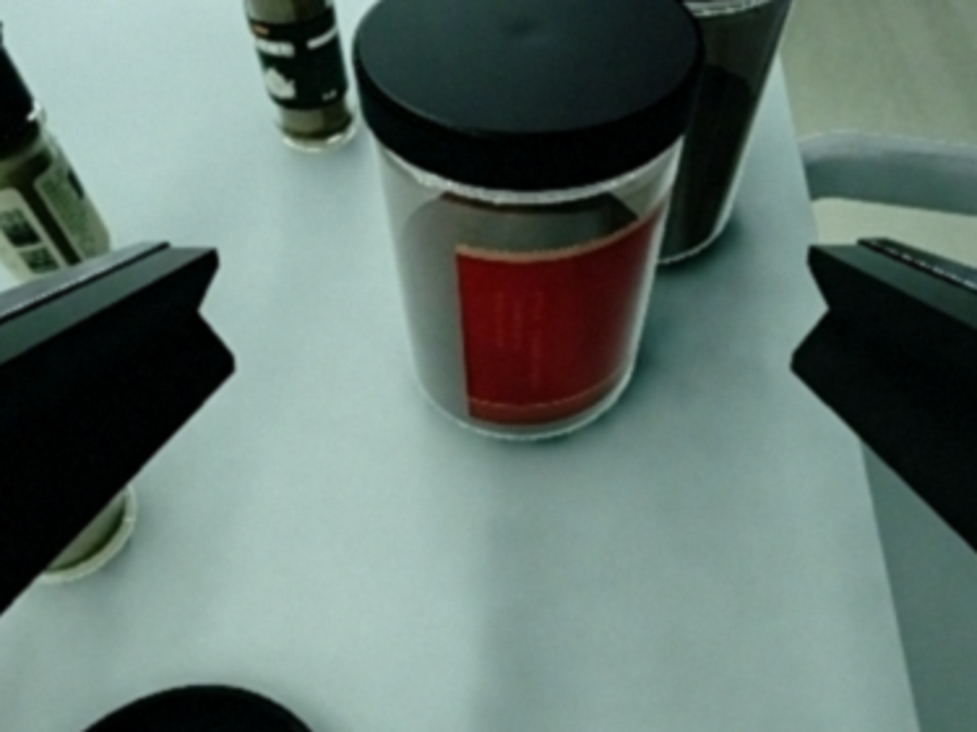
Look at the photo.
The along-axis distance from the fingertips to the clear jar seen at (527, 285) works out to 6 cm.
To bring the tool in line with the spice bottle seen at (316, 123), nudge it left.
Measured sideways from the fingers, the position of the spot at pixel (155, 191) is 16 cm to the left.
